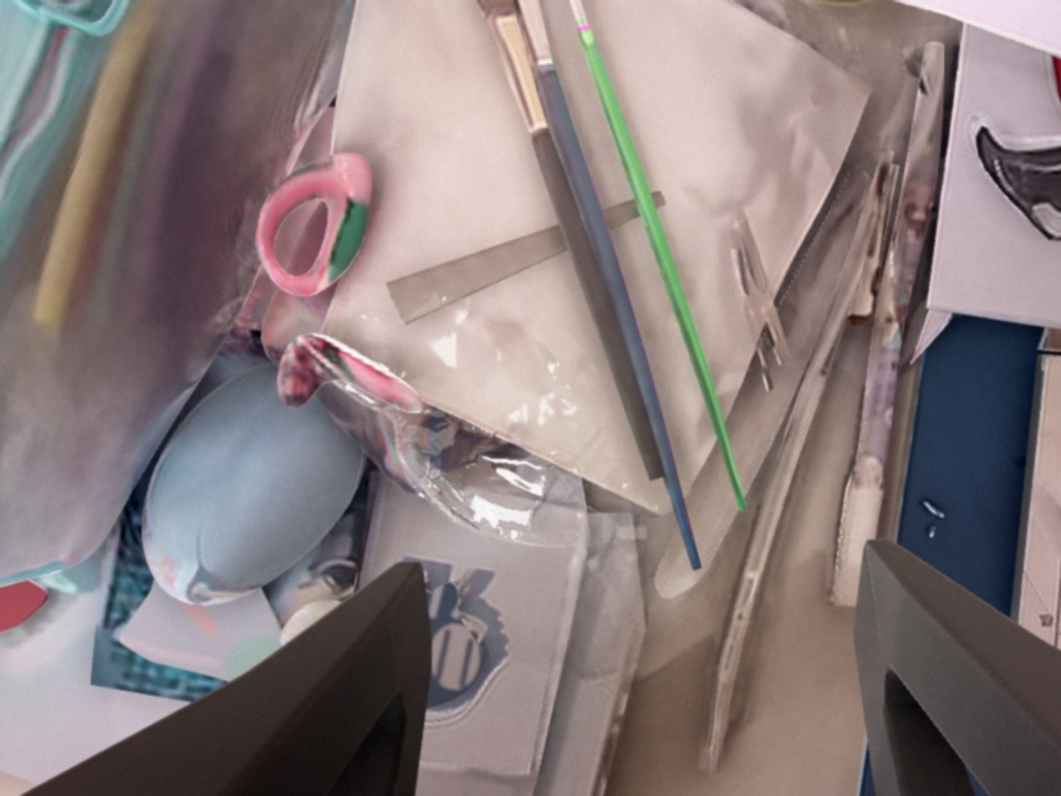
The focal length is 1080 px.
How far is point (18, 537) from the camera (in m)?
0.244
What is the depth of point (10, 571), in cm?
24.8
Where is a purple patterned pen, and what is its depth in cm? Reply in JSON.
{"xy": [878, 387], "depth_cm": 30.1}
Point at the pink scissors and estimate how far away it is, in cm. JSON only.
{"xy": [346, 226], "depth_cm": 24.7}
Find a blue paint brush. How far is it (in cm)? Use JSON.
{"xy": [541, 51], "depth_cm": 26.4}
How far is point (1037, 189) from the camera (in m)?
0.298
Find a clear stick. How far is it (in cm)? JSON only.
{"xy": [847, 291], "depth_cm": 30.1}
